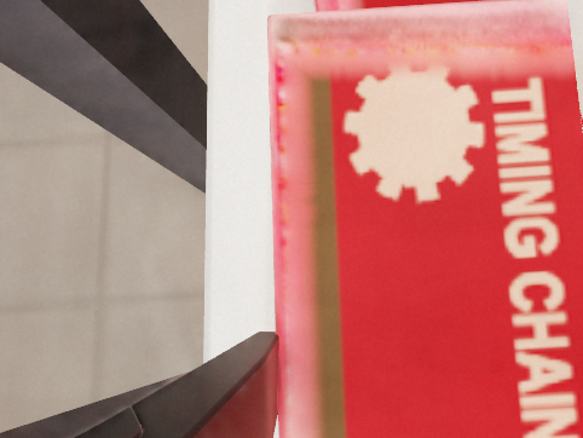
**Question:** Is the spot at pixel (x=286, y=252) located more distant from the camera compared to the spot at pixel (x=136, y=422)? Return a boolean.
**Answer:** True

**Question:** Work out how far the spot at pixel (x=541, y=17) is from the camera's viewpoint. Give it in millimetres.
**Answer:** 107 millimetres.

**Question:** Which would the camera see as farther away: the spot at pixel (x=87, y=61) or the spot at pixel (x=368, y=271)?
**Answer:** The spot at pixel (x=87, y=61).

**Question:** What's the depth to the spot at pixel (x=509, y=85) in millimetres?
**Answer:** 106 millimetres.

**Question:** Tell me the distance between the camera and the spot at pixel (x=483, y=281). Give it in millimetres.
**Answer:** 102 millimetres.

